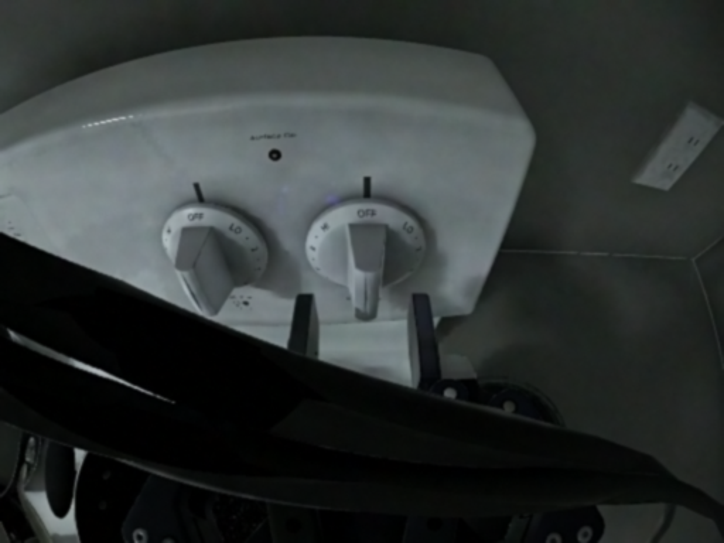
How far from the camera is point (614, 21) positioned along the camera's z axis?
0.415ft

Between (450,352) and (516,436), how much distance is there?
13.08 inches

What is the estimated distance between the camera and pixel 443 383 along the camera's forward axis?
9.4cm

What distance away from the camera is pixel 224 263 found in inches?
5.60

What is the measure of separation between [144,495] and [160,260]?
126 mm

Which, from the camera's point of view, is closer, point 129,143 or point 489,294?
point 129,143

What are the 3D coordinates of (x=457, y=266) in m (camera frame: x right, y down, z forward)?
(0.048, -0.003, 0.163)

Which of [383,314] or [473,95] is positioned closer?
[473,95]

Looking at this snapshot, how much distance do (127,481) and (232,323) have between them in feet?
0.752

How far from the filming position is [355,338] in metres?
0.286

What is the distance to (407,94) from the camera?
0.345 ft

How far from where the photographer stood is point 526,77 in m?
0.182

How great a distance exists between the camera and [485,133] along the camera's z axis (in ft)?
0.362

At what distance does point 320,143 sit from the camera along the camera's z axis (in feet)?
0.375

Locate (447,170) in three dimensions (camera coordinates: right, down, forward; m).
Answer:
(0.033, -0.040, 0.123)

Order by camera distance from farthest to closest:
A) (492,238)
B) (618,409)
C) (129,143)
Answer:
(618,409), (492,238), (129,143)

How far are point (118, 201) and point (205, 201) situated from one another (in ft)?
0.163

